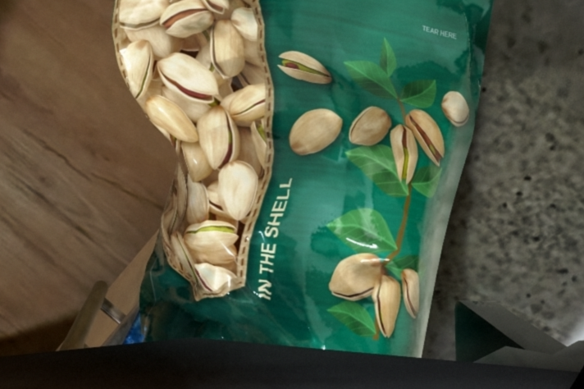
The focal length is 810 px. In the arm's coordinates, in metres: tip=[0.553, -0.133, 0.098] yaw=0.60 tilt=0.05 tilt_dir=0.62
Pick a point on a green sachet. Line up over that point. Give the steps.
Green sachet: pixel (271, 195)
Spot straight below the gripper: (198, 263)
Error right in the image ≈ 0.021 m
Error up in the image ≈ 0.021 m
Image right, in the arm's axes = (cos(yaw), sin(yaw)) = (cos(0.60), sin(0.60)) = (0.825, 0.565)
Image up, in the arm's axes = (-sin(yaw), cos(yaw)) = (-0.565, 0.825)
Move = error right × image right + error up × image up = 0.021 × (0.825, 0.565) + 0.021 × (-0.565, 0.825) = (0.005, 0.029) m
Goal = tip + move = (0.553, -0.133) + (0.005, 0.029) = (0.558, -0.104) m
Distance to move = √(0.005² + 0.029²) = 0.029 m
Lined up before moving (within 0.02 m)? 0.029 ≥ 0.02, so no
